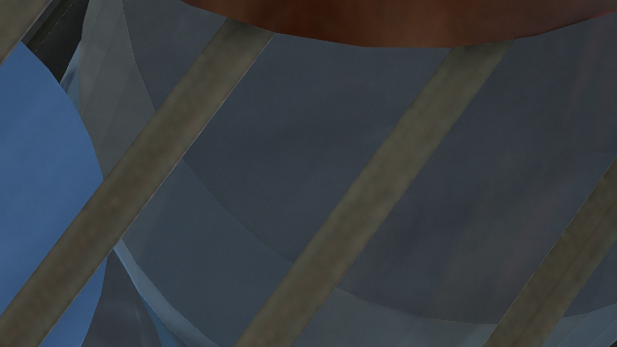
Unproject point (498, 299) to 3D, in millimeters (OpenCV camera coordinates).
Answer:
(14, 9, 279)

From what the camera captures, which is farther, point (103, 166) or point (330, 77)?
point (103, 166)

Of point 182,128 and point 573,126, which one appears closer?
point 182,128

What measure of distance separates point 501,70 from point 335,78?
1.3cm

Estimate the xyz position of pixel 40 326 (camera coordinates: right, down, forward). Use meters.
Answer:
(-0.013, 0.007, 0.180)

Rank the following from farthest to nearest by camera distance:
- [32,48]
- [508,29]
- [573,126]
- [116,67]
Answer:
[32,48], [116,67], [573,126], [508,29]

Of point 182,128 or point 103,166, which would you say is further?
point 103,166

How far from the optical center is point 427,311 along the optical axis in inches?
11.06

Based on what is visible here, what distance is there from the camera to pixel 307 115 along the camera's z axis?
0.875 ft

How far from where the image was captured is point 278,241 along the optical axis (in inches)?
11.02

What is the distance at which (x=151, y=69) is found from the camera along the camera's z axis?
281 millimetres

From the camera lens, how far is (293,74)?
26.5cm

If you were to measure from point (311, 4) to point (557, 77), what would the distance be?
0.266 ft

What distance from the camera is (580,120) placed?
25.8cm

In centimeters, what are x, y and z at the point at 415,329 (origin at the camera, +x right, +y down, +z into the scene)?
(0.8, 1.2, 28.5)

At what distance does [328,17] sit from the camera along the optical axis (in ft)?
0.580

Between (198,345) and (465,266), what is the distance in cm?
4.9

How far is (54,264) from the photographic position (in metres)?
0.181

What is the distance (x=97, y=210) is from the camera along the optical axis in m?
0.182

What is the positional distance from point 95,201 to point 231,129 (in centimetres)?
9.2

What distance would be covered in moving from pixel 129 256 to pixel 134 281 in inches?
0.40

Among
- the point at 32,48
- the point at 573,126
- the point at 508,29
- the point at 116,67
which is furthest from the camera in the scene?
the point at 32,48
